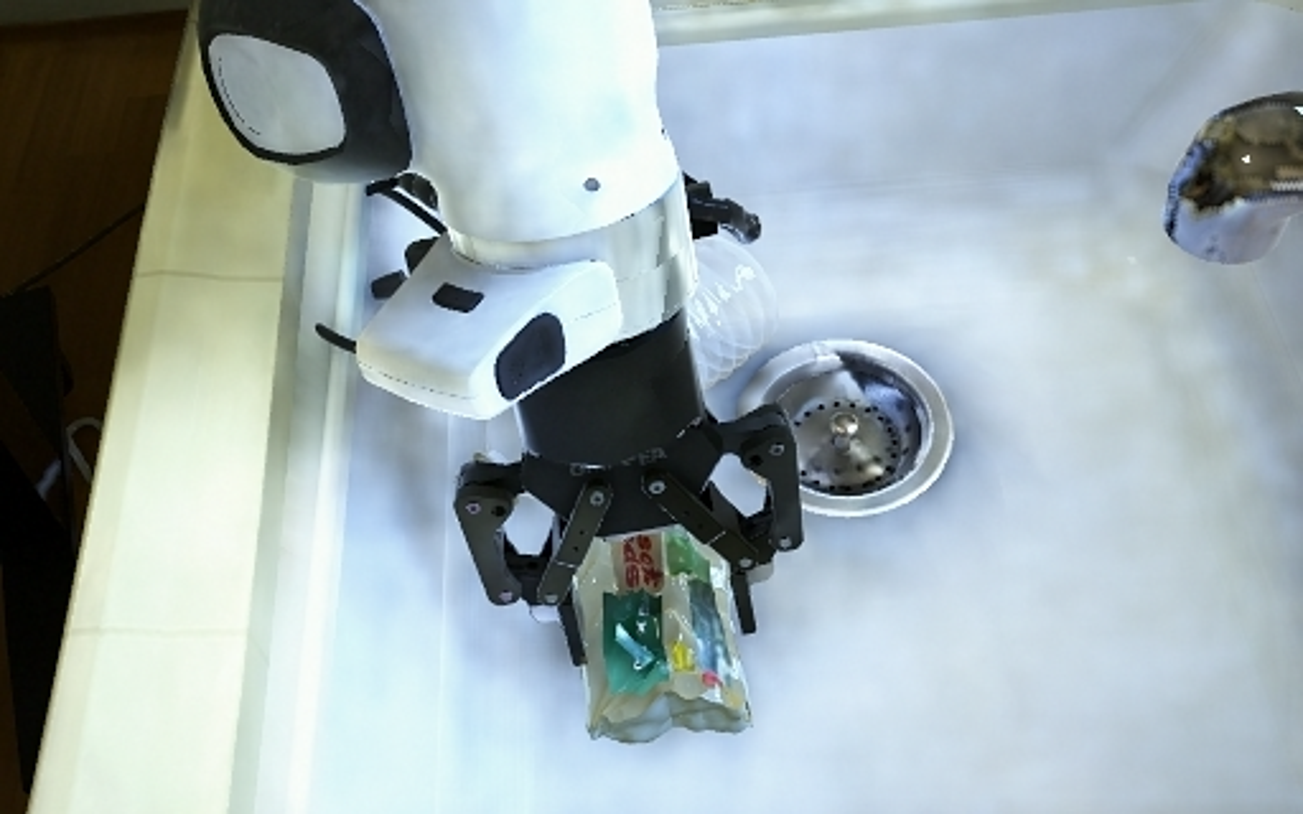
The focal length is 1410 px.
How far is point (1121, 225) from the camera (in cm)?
77.3
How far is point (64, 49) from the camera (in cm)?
208.8
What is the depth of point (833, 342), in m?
0.76
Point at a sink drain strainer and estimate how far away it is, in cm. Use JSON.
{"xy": [841, 443], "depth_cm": 73.4}
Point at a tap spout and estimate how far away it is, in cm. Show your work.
Pixel: (1233, 209)
Opposite edges: (1231, 107), (1231, 264)
Apparent span = 264 - 107 = 157 px
Actual span ≈ 3.4 cm
Depth = focal length × actual span / apparent span = 1410 × 3.4 / 157 = 30.5 cm
